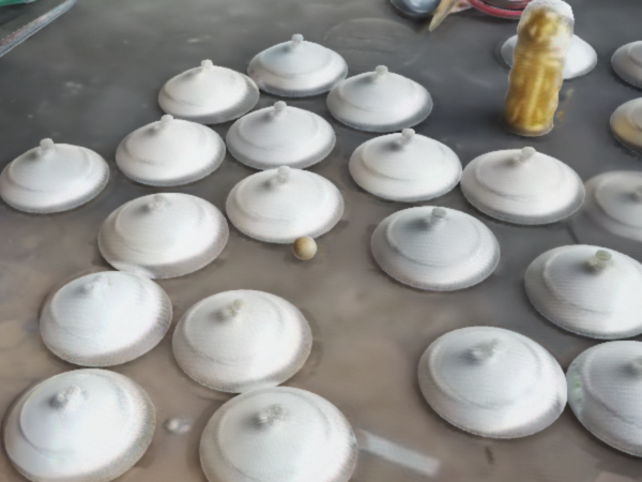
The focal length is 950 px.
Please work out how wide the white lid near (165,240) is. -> Approximately 0.021 m
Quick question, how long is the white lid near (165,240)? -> Approximately 0.032 m
